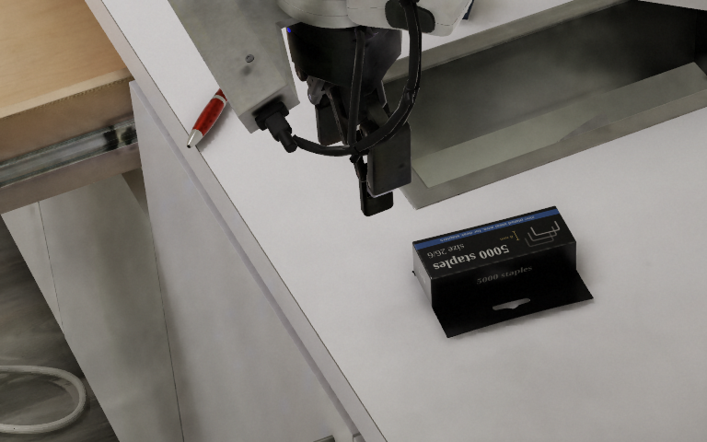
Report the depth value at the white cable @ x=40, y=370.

Estimated at 2.85 m.

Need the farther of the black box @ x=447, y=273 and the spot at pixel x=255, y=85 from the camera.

The farther one is the black box @ x=447, y=273.

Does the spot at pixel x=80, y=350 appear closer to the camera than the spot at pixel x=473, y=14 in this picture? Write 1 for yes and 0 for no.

0

